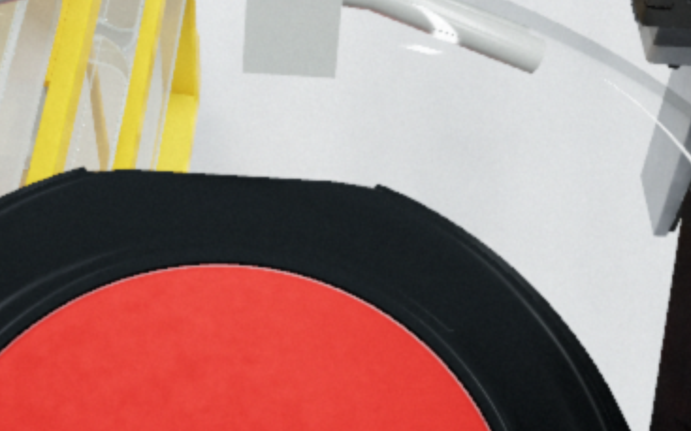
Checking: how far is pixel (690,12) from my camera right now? About 28.7 centimeters.
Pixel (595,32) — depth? About 58.8 centimeters.
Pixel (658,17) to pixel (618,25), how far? About 31.4 centimeters.
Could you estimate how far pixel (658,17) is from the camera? About 28.8 centimeters.
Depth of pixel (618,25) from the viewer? About 59.2 centimeters.
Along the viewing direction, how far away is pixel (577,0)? About 59.9 centimeters.
